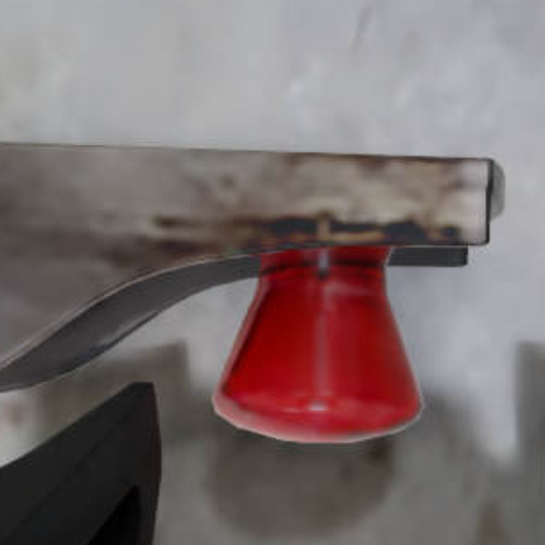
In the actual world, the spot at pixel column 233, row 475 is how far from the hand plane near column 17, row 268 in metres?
0.06
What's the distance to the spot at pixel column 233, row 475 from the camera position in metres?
0.20
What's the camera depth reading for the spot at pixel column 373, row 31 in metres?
0.20
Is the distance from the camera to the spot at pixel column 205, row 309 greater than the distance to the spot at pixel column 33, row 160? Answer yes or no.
yes
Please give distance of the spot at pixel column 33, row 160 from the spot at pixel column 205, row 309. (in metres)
0.05
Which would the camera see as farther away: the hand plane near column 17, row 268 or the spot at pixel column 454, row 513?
spot at pixel column 454, row 513
